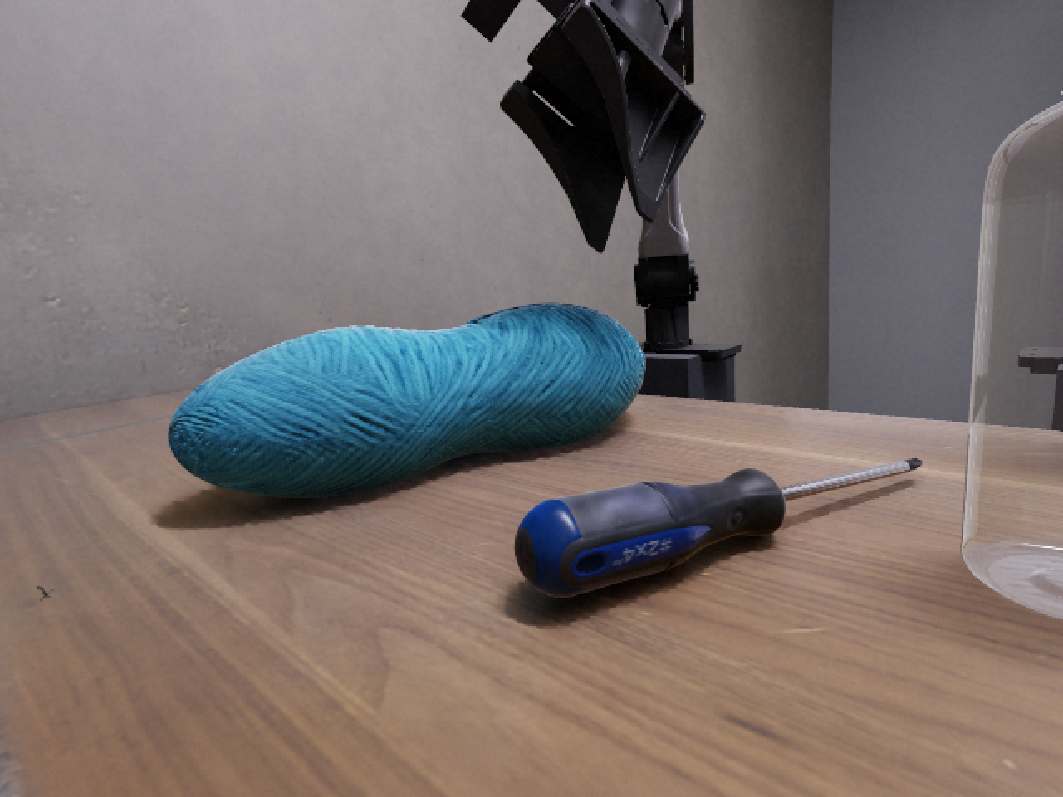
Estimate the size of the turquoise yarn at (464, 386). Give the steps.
True size ~ 28.9 cm
Edges: (169, 446), (642, 351)
Size in the image = sqrt((642 - 169)**2 + (446 - 351)**2) = 482 px
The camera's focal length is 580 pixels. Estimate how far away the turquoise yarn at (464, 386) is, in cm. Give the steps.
Depth = focal length * true size / size in the image = 580 * 28.9 / 482 = 34.8 cm
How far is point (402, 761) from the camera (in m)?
0.140
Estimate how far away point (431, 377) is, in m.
0.333
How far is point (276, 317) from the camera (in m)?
0.932
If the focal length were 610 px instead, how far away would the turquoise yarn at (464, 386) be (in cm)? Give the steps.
Depth = focal length * true size / size in the image = 610 * 28.9 / 482 = 36.6 cm
